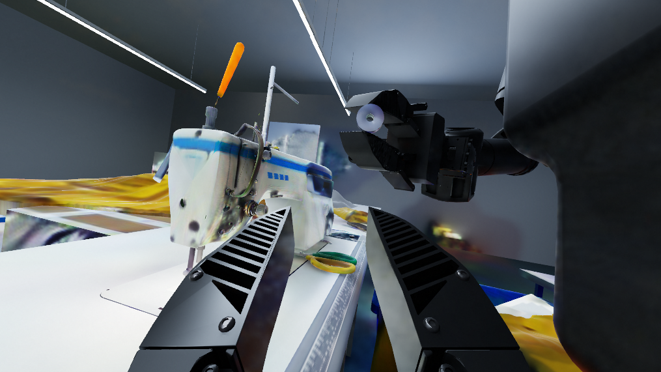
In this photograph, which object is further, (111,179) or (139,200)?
(111,179)

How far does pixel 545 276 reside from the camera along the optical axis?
41.97 inches

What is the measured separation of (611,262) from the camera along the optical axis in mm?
129

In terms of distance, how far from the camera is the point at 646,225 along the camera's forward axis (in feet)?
0.37

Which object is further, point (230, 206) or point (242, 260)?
point (230, 206)

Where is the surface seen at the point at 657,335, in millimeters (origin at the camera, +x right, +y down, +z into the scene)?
(151, 69, 107)

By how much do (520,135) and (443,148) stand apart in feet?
0.34

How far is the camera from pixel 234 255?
0.254ft

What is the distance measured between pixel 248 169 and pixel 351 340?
4.285ft

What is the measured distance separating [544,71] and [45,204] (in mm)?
1109

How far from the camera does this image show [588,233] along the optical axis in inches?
5.72

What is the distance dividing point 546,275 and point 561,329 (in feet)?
4.23

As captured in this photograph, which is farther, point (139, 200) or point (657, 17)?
point (139, 200)

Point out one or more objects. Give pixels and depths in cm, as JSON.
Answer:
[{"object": "thread stand", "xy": [266, 114], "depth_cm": 92.9}, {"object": "bobbin", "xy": [361, 122], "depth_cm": 17.5}, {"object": "orange tapered rod", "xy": [233, 59], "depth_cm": 31.7}, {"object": "white sewing machine", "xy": [206, 159], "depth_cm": 29.1}]

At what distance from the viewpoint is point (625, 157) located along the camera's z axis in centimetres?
12.2

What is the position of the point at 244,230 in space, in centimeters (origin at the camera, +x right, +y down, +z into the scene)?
(-3.4, 1.8, 9.0)

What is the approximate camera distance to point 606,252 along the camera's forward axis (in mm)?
133

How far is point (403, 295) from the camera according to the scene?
6.4cm
